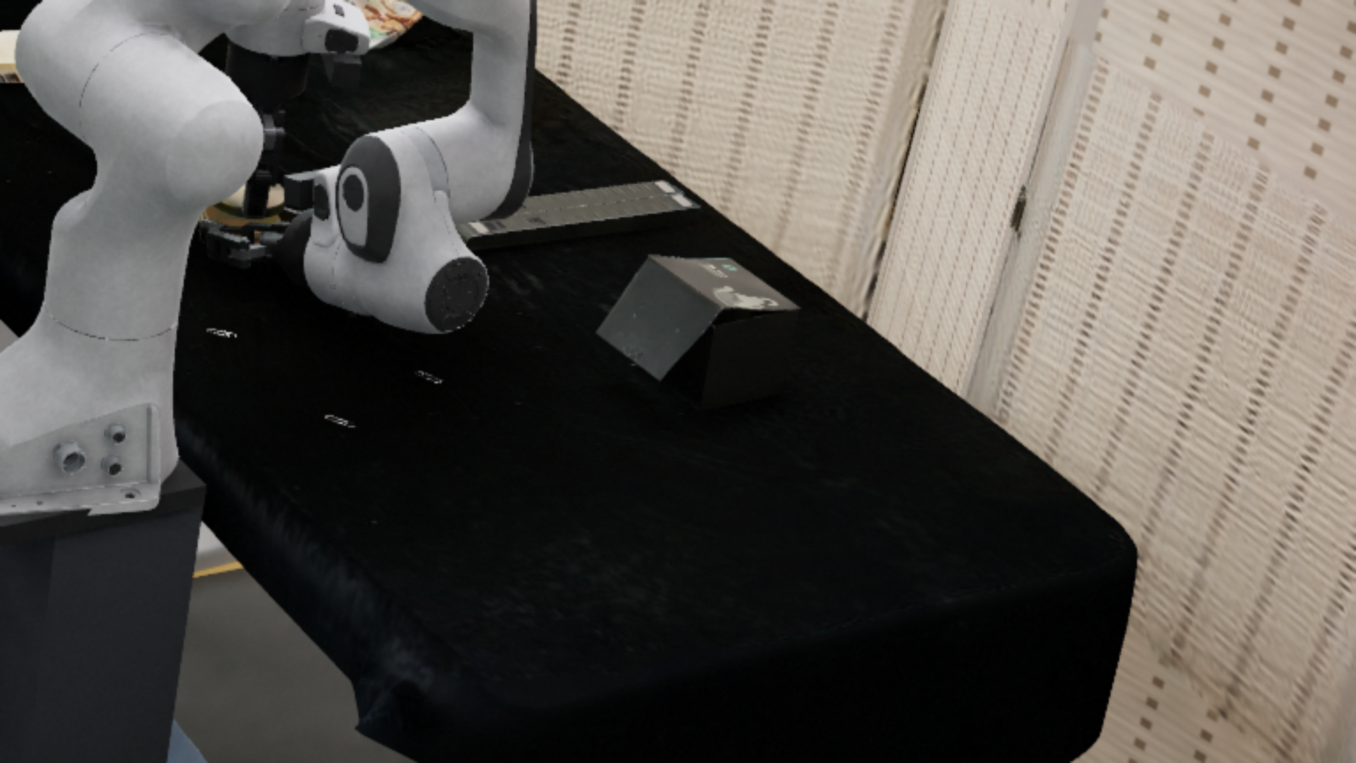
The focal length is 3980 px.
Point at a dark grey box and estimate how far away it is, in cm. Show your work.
Pixel: (707, 304)
Endpoints: (632, 277), (783, 382)
Size in pixels = √((783 - 632)² + (382 - 277)²) = 184 px
True size ≈ 17.3 cm
Distance = focal length · true size / size in pixels = 3980 · 17.3 / 184 = 374.2 cm
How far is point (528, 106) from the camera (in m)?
3.512
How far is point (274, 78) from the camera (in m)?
3.617
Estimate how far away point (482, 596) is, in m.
3.265
